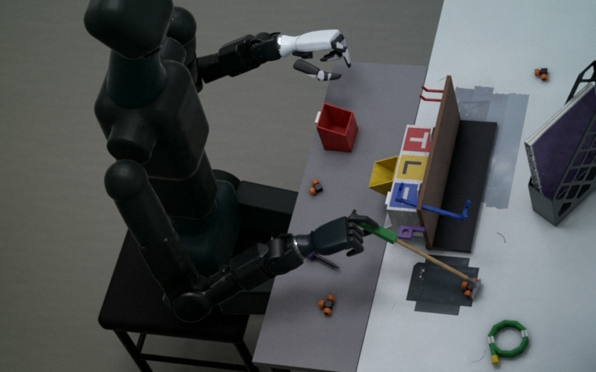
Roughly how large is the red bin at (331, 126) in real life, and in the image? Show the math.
Real size ≈ 11.0 cm
Opposite edges: (329, 150), (341, 108)
Apparent size = sqrt((341 - 329)^2 + (150 - 108)^2) = 44 px
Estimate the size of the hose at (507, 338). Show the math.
Real size ≈ 8.9 cm
Opposite edges: (489, 347), (526, 330)
Apparent size = sqrt((526 - 489)^2 + (347 - 330)^2) = 41 px
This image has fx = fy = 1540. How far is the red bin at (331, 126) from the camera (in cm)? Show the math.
Depth = focal length * real size / apparent size = 1540 * 11.0 / 44 = 385.0 cm
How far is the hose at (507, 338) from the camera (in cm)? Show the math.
Depth = focal length * real size / apparent size = 1540 * 8.9 / 41 = 334.3 cm
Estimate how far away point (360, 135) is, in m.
3.76
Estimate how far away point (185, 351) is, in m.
4.40
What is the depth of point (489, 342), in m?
3.34
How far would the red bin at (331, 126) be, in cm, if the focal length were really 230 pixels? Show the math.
Depth = focal length * real size / apparent size = 230 * 11.0 / 44 = 57.5 cm
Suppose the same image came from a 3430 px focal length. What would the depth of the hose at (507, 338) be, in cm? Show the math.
Depth = focal length * real size / apparent size = 3430 * 8.9 / 41 = 744.6 cm
